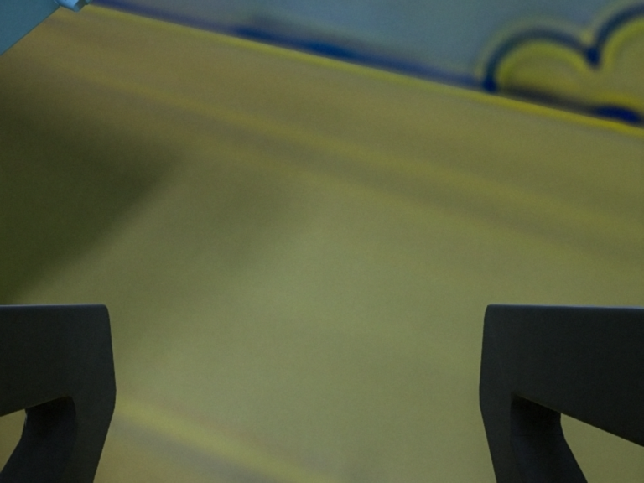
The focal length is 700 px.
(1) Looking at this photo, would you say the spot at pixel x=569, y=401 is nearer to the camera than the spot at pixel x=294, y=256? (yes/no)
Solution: yes
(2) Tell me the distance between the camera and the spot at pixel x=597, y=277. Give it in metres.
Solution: 0.174
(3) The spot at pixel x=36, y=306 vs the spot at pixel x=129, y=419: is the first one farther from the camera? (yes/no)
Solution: no
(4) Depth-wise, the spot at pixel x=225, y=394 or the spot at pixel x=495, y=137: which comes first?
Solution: spot at pixel x=225, y=394
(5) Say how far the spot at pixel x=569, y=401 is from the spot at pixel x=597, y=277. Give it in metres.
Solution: 0.122
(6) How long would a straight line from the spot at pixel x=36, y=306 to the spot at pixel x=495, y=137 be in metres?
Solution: 0.168
